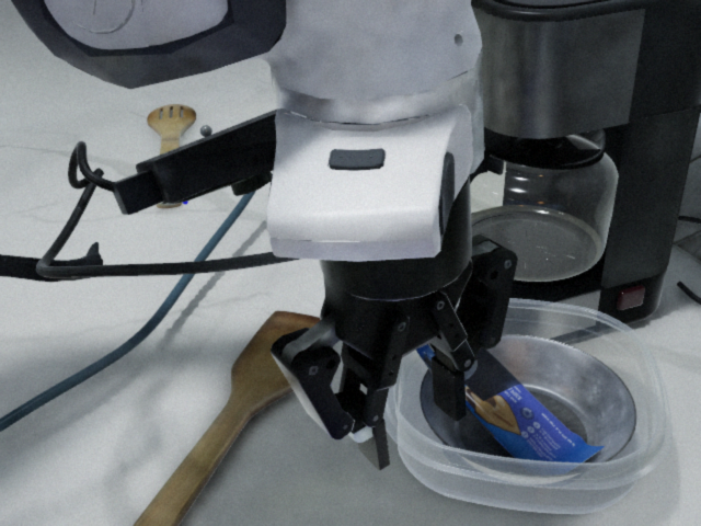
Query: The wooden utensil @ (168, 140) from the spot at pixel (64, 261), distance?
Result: 21.4 inches
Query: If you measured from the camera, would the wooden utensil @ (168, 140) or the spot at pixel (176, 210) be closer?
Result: the spot at pixel (176, 210)
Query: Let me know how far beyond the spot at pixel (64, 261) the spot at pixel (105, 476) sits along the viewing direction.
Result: 3.3 inches
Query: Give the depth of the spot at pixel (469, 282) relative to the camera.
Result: 17.7 inches
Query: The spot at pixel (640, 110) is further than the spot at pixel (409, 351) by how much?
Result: 4.3 inches
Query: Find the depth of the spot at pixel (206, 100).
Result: 42.7 inches
